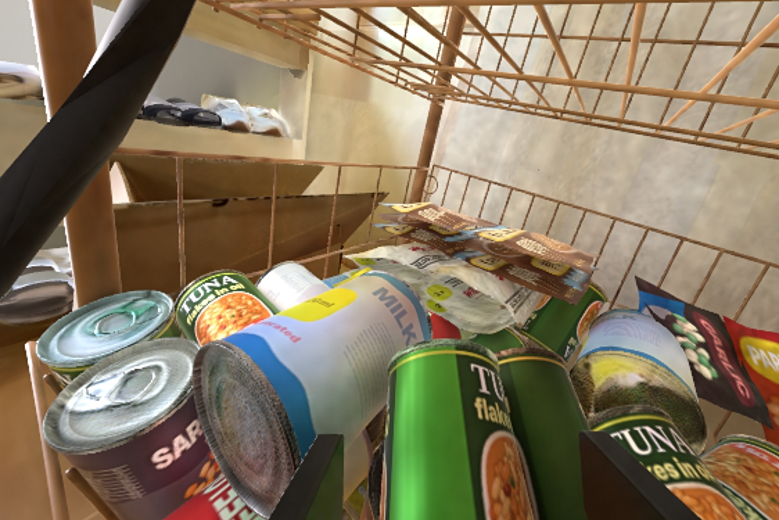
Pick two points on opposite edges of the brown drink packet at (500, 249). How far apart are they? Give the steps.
Actual span ≈ 21.2 cm
Endpoints: (399, 213), (590, 281)
Span in the image = √((590 - 399)² + (281 - 213)²) = 203 px
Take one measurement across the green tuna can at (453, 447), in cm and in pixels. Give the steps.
Actual span ≈ 4.8 cm
Endpoints: (383, 447), (516, 447)
Span in the image = 516 - 383 = 133 px
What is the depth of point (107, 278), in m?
0.172
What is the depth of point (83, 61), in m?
0.137
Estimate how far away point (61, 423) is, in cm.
11.6
